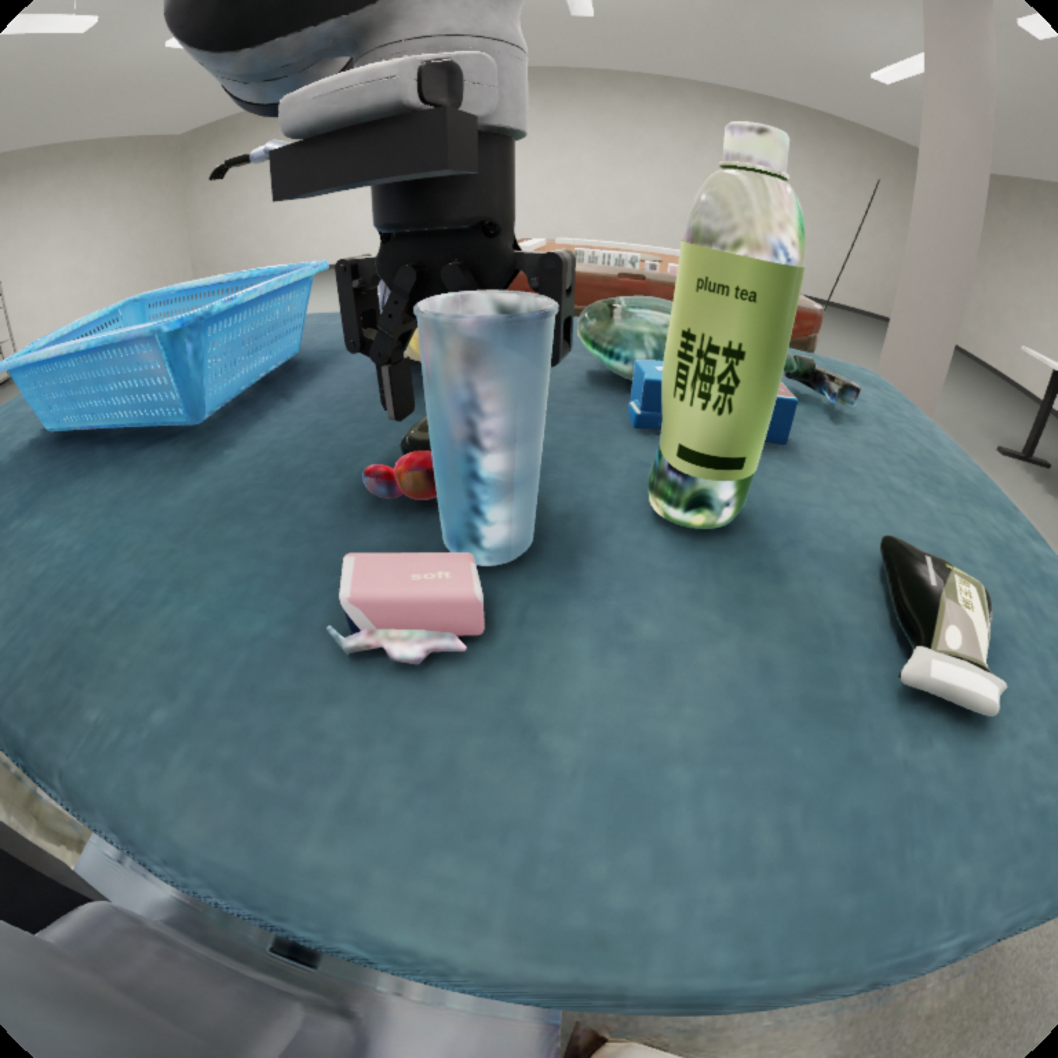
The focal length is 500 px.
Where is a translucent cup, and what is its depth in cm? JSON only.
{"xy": [507, 345], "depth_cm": 16.7}
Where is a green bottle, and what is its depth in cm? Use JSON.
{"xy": [761, 214], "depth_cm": 16.1}
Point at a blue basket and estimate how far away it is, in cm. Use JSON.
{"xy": [177, 365], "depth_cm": 30.4}
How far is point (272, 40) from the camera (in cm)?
11.9
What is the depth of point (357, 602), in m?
0.183
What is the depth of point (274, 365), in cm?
45.0
